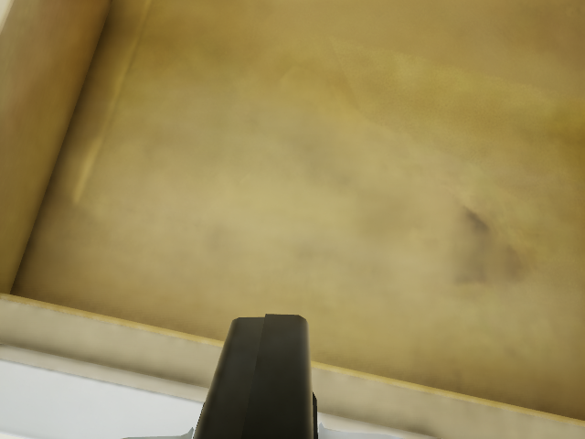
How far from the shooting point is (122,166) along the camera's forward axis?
10.75 inches

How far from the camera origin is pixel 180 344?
0.176m

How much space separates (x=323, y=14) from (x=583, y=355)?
9.85 inches

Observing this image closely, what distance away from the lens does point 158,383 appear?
0.160 metres

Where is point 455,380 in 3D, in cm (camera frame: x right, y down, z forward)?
(8.7, 8.6, 26.5)

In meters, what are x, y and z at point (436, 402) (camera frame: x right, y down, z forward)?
(0.052, 0.067, 0.180)

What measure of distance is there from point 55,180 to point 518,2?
1.006ft

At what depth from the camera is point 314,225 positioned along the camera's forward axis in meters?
0.276

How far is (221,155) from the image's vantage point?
0.919ft

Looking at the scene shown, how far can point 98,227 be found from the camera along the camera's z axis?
26.5cm

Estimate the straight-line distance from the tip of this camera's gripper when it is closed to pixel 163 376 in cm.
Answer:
10.7

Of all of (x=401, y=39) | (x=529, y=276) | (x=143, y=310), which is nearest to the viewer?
(x=143, y=310)

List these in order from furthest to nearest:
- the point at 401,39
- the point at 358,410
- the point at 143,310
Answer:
the point at 401,39, the point at 143,310, the point at 358,410

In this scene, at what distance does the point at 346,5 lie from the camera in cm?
31.0

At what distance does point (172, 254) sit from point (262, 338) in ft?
0.683

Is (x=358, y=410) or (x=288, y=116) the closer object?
(x=358, y=410)

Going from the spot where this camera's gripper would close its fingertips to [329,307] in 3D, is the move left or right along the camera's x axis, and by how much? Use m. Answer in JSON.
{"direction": "right", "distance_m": 0.024}

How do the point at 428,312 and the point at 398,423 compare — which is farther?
the point at 428,312

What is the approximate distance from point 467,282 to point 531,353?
0.168 feet

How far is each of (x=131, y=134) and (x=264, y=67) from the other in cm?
8.7

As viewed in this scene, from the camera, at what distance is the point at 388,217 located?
0.924 ft

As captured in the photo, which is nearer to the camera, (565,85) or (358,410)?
(358,410)

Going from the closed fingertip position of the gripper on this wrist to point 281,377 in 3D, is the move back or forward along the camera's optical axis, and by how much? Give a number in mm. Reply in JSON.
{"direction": "back", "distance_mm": 23}

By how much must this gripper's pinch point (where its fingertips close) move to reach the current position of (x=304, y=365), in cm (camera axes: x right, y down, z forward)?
(0.5, -0.7, -1.9)

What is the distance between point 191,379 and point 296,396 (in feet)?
0.435

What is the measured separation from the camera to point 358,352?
10.37 inches

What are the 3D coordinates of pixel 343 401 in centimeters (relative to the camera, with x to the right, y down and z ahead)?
(1.8, 6.5, 17.7)
